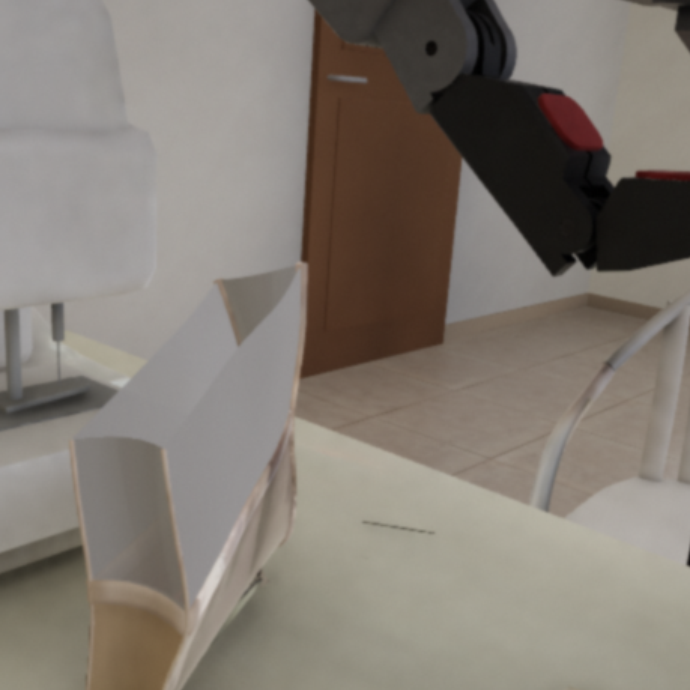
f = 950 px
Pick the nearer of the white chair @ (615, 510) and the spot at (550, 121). the spot at (550, 121)
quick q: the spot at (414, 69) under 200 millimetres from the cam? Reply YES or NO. NO
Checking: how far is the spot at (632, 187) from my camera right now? 353 millimetres
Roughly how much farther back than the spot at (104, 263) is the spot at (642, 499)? 986 millimetres
